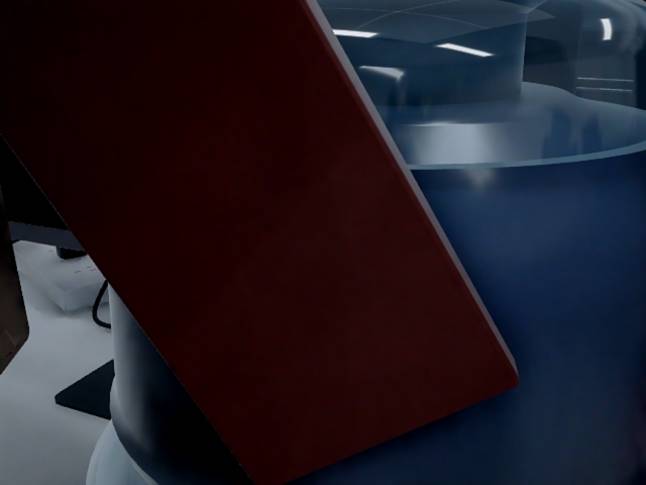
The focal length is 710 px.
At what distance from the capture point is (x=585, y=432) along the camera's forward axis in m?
0.067

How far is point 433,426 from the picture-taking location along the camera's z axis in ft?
0.204

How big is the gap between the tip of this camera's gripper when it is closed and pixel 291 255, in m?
0.023

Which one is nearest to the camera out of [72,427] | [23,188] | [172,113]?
[172,113]

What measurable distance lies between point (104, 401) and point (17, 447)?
0.247ft

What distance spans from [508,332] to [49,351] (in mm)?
691

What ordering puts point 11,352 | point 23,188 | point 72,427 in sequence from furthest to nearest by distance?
1. point 23,188
2. point 72,427
3. point 11,352

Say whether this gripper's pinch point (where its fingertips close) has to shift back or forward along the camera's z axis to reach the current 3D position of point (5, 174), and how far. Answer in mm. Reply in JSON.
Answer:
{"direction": "forward", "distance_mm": 568}

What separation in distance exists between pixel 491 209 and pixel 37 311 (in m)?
0.790

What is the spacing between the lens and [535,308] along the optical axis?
0.061 metres

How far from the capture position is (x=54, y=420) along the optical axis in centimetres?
56.9

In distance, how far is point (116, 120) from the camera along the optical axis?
1.93 inches

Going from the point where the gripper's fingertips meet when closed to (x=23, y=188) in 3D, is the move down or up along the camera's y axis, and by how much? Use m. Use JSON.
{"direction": "up", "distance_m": 0.049}

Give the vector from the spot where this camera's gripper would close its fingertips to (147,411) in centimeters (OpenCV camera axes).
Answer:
(-2.4, 1.8, 0.3)

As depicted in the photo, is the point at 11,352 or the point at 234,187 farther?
the point at 11,352

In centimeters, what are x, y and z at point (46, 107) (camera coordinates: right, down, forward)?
(-1.9, -0.9, 4.9)

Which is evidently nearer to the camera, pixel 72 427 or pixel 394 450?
pixel 394 450

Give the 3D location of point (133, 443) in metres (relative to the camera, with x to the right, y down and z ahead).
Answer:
(-0.021, 0.023, 0.080)

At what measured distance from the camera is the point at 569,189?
0.062 metres

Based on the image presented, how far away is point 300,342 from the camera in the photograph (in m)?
0.054

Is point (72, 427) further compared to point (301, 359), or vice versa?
point (72, 427)

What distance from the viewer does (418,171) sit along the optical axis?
6.0 cm

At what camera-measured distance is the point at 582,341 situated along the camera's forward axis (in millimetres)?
63

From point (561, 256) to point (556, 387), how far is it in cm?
1.2

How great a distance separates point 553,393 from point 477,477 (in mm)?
10

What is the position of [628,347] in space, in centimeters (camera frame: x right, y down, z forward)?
(2.9, 1.0, 6.7)

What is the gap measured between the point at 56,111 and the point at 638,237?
2.02 inches
